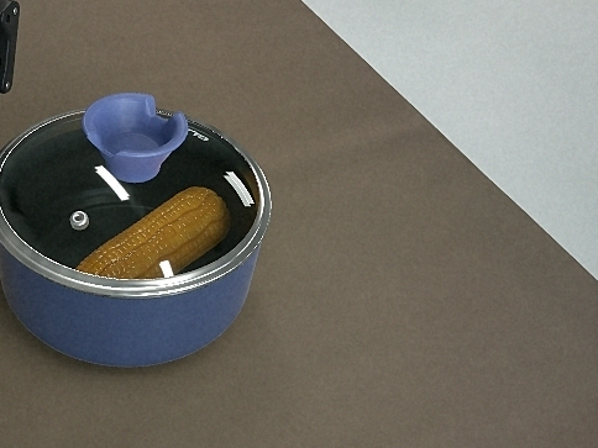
1. The blue pot near [57, 315] and the clear lid near [109, 180]: distance?
a: 7 inches
b: 3 inches
c: 34 inches
d: 15 inches
b
2. Distance of the spot at [386, 398] relative to the spot at [92, 352]?
a: 4 inches
b: 15 inches
c: 7 inches
c
3. What is the distance between the spot at [25, 109] and the spot at [37, 295], measured point to point?
a: 4 inches
b: 7 inches
c: 10 inches
d: 3 inches
c
4. Say whether the spot at [256, 284] sits closer to the lens than the blue pot near [57, 315] does.
a: Yes
b: No
b
5. Can you tell how far the clear lid near [109, 180] is from the camera?
a: 17 inches
b: 9 inches
c: 12 inches
a
6. Depth estimate for the spot at [297, 217], please.
a: 48 inches
b: 101 inches
c: 23 inches
c
7. Checking: how far is the spot at [386, 398] from my camera right now?
a: 19 inches
b: 123 inches
c: 66 inches
d: 36 inches
a
8. Next: the spot at [37, 295] or the spot at [465, 222], which is closer to the camera?
a: the spot at [37, 295]
b: the spot at [465, 222]
a
